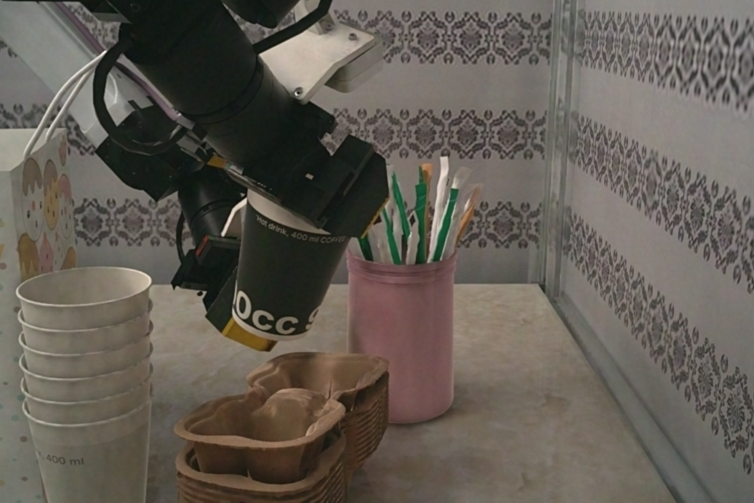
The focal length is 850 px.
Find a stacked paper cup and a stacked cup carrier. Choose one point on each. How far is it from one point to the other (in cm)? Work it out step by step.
Stacked paper cup: pixel (80, 291), depth ≈ 61.7 cm
Stacked cup carrier: pixel (239, 483), depth ≈ 52.7 cm
Gap across the image ≈ 17.2 cm
Depth gap = 61.7 - 52.7 = 9.0 cm
Distance = √(gap across the image² + depth gap²) = √(17.2² + 9.0²) = 19.4 cm
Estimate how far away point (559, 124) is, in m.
1.142
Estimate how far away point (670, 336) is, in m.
0.806
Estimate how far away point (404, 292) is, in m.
0.755
